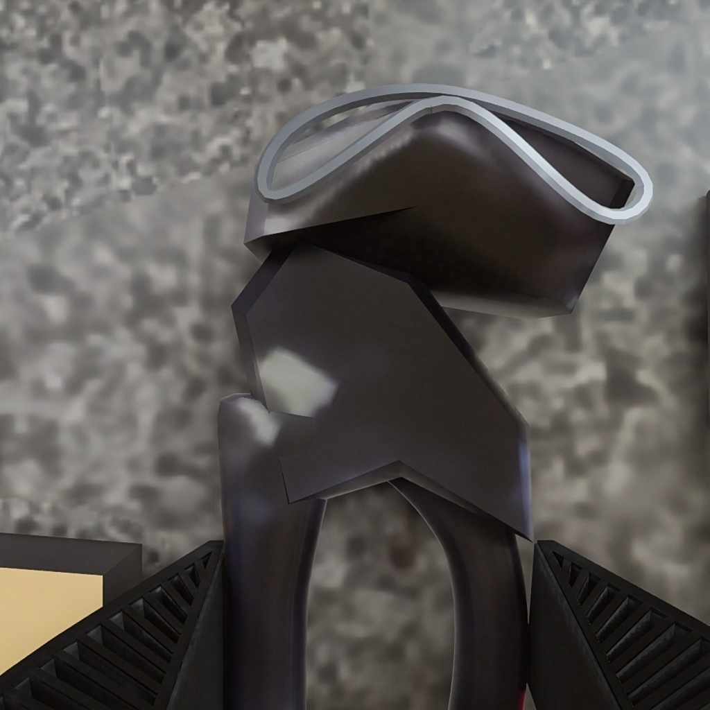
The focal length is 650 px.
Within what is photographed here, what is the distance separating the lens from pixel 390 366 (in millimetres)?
96

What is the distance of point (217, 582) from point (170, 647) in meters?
0.015

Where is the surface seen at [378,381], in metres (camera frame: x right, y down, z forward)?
(0.004, 0.004, 0.096)

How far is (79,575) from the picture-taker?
0.107 meters

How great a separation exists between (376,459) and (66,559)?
6.0 cm

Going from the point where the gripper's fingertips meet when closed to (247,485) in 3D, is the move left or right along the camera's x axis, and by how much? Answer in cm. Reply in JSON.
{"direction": "left", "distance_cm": 2.0}

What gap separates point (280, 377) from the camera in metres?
0.095

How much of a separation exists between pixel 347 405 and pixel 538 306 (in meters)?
0.032

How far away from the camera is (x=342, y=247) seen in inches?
3.71

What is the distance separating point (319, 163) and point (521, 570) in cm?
7.2

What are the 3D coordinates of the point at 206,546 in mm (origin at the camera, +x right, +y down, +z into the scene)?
(-24, 31, 105)

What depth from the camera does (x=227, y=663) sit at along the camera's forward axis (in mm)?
100

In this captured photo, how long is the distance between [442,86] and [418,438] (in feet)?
0.159

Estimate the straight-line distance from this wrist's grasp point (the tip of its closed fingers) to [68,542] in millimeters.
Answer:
60

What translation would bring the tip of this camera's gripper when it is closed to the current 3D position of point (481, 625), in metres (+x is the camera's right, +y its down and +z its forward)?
(0.016, 0.002, -0.007)

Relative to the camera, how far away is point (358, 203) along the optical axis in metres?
0.087

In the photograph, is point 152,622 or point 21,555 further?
point 21,555

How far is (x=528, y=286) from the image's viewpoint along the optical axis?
0.092 meters

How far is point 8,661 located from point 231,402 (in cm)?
5.9

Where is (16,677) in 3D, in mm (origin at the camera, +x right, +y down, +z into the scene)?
(-40, 38, 78)

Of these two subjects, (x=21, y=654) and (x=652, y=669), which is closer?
(x=652, y=669)

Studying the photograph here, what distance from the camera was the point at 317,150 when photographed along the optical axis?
8.5cm

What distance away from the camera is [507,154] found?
86 mm
